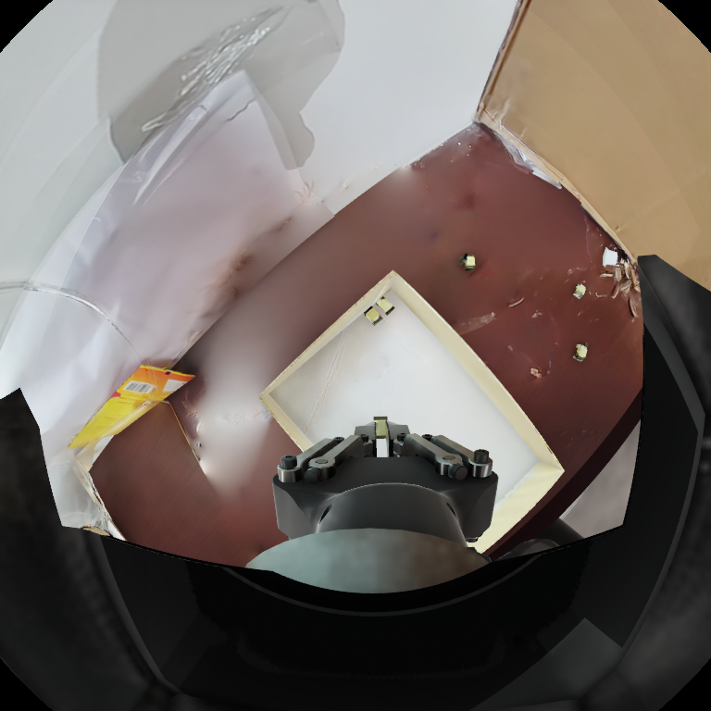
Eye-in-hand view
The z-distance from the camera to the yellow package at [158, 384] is 0.288 metres.
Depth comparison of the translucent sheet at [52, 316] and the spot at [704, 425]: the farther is the translucent sheet at [52, 316].
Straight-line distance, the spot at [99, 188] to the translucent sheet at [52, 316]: 0.090 metres.
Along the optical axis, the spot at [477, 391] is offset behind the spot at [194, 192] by 0.135 metres.
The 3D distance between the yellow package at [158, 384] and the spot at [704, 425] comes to 0.358 metres.
